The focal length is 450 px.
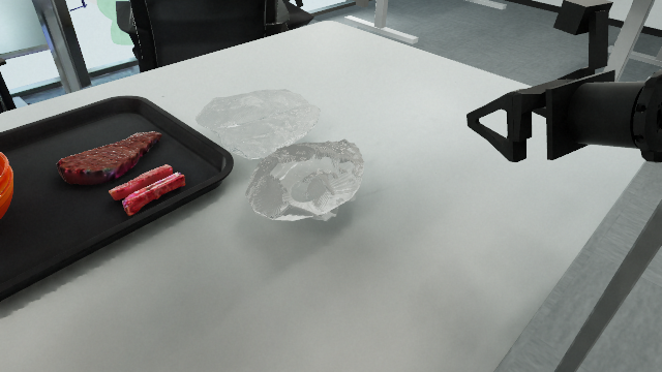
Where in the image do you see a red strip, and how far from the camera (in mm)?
(130, 210), 535 mm

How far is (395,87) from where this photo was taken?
86.3cm

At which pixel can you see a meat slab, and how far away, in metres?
(89, 169), 0.573 metres

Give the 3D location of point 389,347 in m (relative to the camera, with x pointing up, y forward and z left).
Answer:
(-0.150, 0.412, -0.054)

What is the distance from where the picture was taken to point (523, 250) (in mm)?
519

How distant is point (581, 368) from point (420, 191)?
3.358ft

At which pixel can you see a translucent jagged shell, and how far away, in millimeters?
(327, 173), 525 millimeters

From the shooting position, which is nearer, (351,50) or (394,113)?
(394,113)

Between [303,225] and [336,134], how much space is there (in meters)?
0.221

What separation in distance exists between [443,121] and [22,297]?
0.631 meters

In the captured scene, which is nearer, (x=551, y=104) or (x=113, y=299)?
(x=551, y=104)

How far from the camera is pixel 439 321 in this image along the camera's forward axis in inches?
17.18

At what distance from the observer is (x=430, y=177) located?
24.77 inches

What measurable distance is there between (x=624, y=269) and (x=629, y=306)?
94.4 centimetres

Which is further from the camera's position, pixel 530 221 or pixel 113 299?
pixel 530 221

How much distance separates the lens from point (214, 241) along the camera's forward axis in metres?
0.514

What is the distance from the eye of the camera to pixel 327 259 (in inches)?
19.56

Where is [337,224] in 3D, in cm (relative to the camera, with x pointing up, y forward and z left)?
(-4.7, 54.4, -0.8)

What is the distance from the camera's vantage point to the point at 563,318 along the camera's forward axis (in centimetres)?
139.7

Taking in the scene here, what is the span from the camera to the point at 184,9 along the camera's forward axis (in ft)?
4.880
